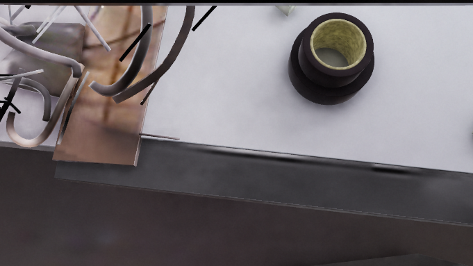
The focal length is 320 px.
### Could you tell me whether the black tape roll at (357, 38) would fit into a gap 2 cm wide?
No.

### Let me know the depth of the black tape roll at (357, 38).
0.221 m.

